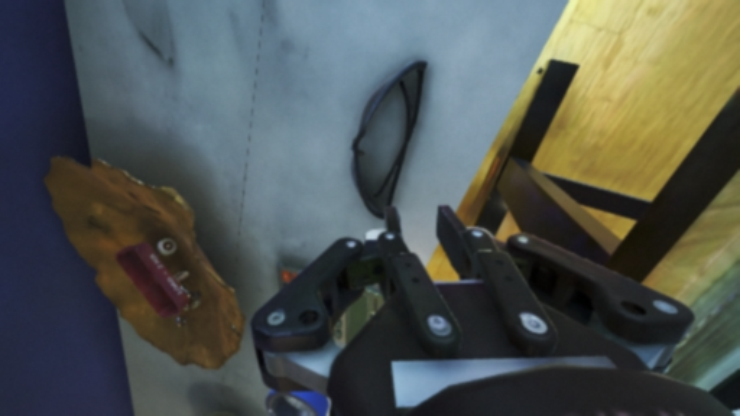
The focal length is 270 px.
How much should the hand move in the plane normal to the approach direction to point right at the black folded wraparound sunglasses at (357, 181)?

38 millimeters left, then 8 millimeters up

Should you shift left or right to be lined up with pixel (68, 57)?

left

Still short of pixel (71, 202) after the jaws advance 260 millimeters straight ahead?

no

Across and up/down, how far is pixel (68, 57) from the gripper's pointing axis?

375 millimeters left, then 115 millimeters up

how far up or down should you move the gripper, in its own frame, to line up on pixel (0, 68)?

98 millimeters up

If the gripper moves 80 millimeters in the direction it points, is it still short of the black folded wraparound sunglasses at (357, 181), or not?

no

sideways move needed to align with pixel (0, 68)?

394 millimeters left

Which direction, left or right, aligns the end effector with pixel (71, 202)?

left

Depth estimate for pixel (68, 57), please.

311 millimeters

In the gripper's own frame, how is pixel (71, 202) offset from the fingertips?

399 millimeters left, then 50 millimeters down, then 165 millimeters forward

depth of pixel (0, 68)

267 millimeters

